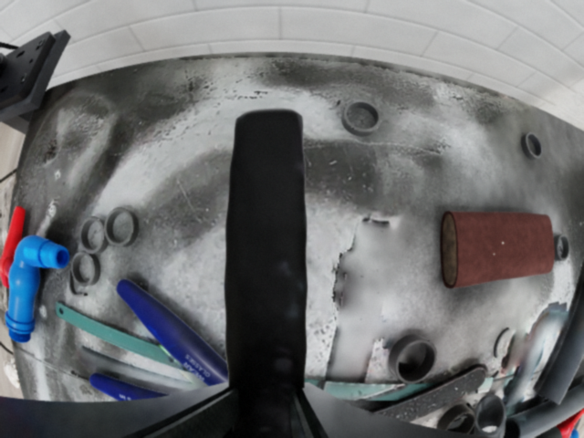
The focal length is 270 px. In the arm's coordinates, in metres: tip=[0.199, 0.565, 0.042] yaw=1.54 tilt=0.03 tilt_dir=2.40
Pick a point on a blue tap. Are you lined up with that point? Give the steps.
Blue tap: at (12, 264)
Where the gripper would land: (277, 340)
Gap right in the image ≈ -0.182 m
Gap up in the image ≈ 0.030 m
Image right, in the arm's axes = (cos(yaw), sin(yaw)) = (cos(1.54), sin(1.54)) = (0.031, 1.000)
Image up, in the arm's axes = (-sin(yaw), cos(yaw)) = (-1.000, 0.031)
Move = gap right · image right + gap up · image up = -0.182 · (0.031, 1.000) + 0.030 · (-1.000, 0.031) = (-0.036, -0.181) m
Goal = tip + move = (0.199, 0.565) + (-0.036, -0.181) = (0.163, 0.384) m
Length of the move = √((-0.036)² + (-0.181)²) = 0.185 m
Lined up (within 0.02 m)? 0.185 ≥ 0.02, so no
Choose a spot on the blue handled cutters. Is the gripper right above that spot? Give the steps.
Blue handled cutters: at (160, 317)
Where the gripper would land: (277, 340)
Gap right in the image ≈ -0.059 m
Gap up in the image ≈ 0.013 m
Image right, in the arm's axes = (cos(yaw), sin(yaw)) = (cos(1.54), sin(1.54)) = (0.031, 1.000)
Image up, in the arm's axes = (-sin(yaw), cos(yaw)) = (-1.000, 0.031)
Move = gap right · image right + gap up · image up = -0.059 · (0.031, 1.000) + 0.013 · (-1.000, 0.031) = (-0.015, -0.059) m
Goal = tip + move = (0.199, 0.565) + (-0.015, -0.059) = (0.184, 0.506) m
Length of the move = √((-0.015)² + (-0.059)²) = 0.061 m
Lined up (within 0.02 m)? 0.061 ≥ 0.02, so no
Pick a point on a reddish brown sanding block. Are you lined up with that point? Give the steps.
Reddish brown sanding block: at (466, 261)
Where the gripper would land: (277, 340)
Gap right in the image ≈ 0.098 m
Gap up in the image ≈ 0.040 m
Image right, in the arm's axes = (cos(yaw), sin(yaw)) = (cos(1.54), sin(1.54)) = (0.031, 1.000)
Image up, in the arm's axes = (-sin(yaw), cos(yaw)) = (-1.000, 0.031)
Move = gap right · image right + gap up · image up = 0.098 · (0.031, 1.000) + 0.040 · (-1.000, 0.031) = (-0.037, 0.099) m
Goal = tip + move = (0.199, 0.565) + (-0.037, 0.099) = (0.162, 0.664) m
Length of the move = √((-0.037)² + 0.099²) = 0.106 m
Lined up (within 0.02 m)? 0.106 ≥ 0.02, so no
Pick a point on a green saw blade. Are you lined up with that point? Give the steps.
Green saw blade: at (88, 326)
Where the gripper would land: (277, 340)
Gap right in the image ≈ -0.121 m
Gap up in the image ≈ -0.005 m (measured parallel to the ground, though from here the point appears above the landing spot)
Image right, in the arm's axes = (cos(yaw), sin(yaw)) = (cos(1.54), sin(1.54)) = (0.031, 1.000)
Image up, in the arm's axes = (-sin(yaw), cos(yaw)) = (-1.000, 0.031)
Move = gap right · image right + gap up · image up = -0.121 · (0.031, 1.000) + (-0.005) · (-1.000, 0.031) = (0.001, -0.121) m
Goal = tip + move = (0.199, 0.565) + (0.001, -0.121) = (0.200, 0.444) m
Length of the move = √(0.001² + (-0.121)²) = 0.121 m
Lined up (within 0.02 m)? 0.121 ≥ 0.02, so no
